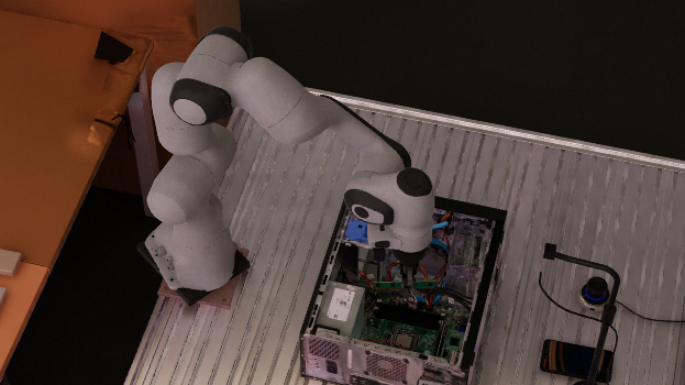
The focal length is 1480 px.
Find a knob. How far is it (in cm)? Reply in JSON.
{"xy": [588, 293], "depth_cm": 336.9}
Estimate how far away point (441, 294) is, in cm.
329.1
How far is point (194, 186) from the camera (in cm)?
304.7
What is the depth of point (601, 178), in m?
3.62
